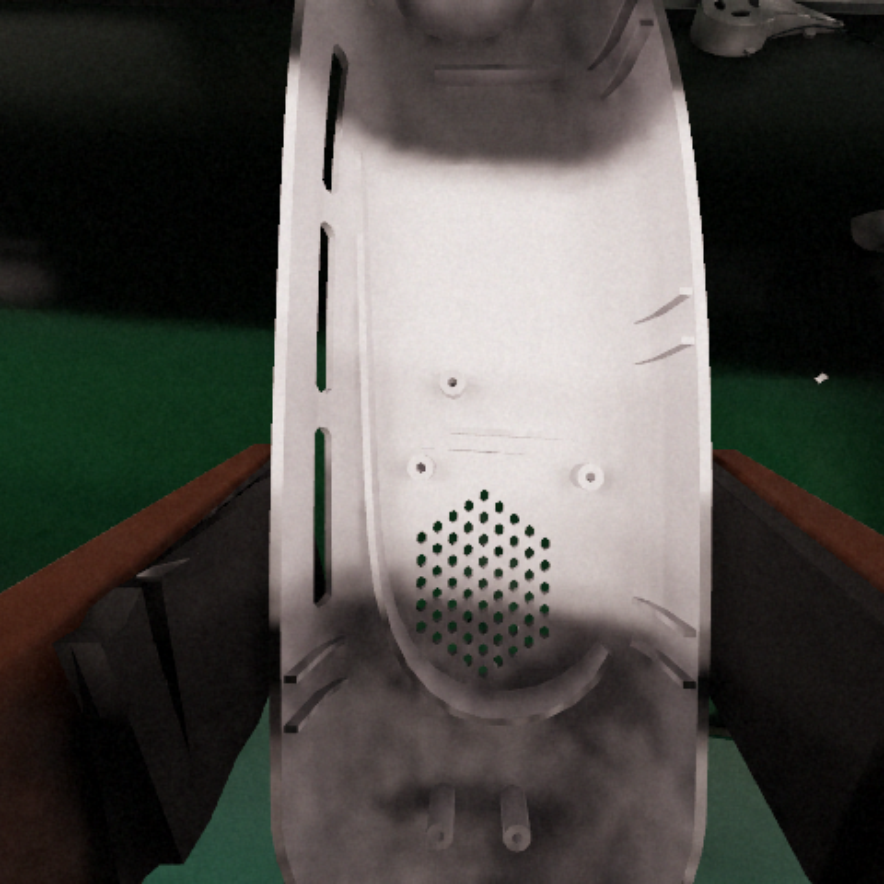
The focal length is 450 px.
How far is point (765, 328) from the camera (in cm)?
21.6
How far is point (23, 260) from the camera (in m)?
0.248
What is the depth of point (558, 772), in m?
0.071
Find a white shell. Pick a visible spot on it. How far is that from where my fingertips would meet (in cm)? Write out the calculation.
Where the fingertips would meet: at (491, 534), depth ≈ 6.7 cm
White shell: at (511, 220), depth ≈ 7.5 cm
Ahead = object depth - fingertip depth = 7.5 - 6.7 = 0.8 cm
Right of the fingertips ≈ 0.3 cm
Down from the fingertips ≈ -5.0 cm
Straight-line distance = √(ahead² + right² + down²) = √(0.8² + 0.3² + (-5.0)²) = 5.1 cm
